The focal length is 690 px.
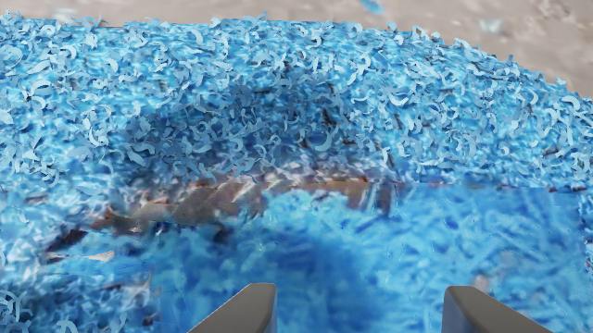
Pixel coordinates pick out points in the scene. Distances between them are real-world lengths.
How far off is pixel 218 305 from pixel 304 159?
300mm

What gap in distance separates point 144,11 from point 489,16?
708mm

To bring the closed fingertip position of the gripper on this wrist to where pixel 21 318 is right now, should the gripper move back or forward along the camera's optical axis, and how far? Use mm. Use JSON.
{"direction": "forward", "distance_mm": 764}

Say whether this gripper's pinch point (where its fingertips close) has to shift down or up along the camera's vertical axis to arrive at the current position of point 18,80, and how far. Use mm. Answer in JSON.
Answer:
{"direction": "up", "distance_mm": 164}

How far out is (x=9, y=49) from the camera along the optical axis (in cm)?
114.7

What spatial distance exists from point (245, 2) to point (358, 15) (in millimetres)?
228

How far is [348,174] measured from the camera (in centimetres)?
109.7

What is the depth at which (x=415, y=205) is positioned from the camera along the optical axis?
109.7 cm

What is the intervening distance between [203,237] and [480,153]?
52.5 cm

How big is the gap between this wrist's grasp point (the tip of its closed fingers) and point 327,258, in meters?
0.876

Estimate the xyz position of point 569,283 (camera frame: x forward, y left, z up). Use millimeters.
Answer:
(1065, -422, -181)

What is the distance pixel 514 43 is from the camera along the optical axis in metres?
1.395

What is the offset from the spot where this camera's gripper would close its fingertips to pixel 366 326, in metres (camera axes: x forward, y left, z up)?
(0.806, -0.083, -0.189)

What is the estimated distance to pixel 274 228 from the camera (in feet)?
3.265

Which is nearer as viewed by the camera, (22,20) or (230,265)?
(230,265)

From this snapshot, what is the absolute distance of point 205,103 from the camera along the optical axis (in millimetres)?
1137

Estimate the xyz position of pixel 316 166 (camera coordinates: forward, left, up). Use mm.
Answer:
(1096, -32, 1)

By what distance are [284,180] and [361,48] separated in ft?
1.177

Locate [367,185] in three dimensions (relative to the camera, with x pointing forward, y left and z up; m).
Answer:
(1.089, -0.112, -0.030)

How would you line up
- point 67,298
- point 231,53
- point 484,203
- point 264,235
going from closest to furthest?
point 67,298
point 264,235
point 484,203
point 231,53

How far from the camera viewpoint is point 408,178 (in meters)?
1.141

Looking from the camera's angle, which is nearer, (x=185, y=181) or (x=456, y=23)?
(x=185, y=181)

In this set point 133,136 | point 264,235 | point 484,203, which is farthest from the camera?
point 484,203

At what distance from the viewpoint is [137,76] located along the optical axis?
3.746 ft

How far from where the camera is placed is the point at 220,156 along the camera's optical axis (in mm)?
1069

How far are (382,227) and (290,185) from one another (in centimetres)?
15.3
